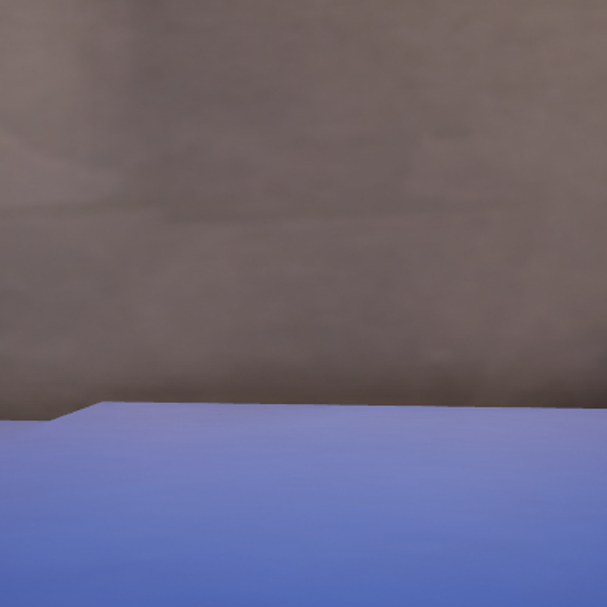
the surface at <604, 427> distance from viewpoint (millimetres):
110
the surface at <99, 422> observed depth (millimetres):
109
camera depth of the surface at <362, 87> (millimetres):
143
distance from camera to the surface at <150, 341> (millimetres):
144
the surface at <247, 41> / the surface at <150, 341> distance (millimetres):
44
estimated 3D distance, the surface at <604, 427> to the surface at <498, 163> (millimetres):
46
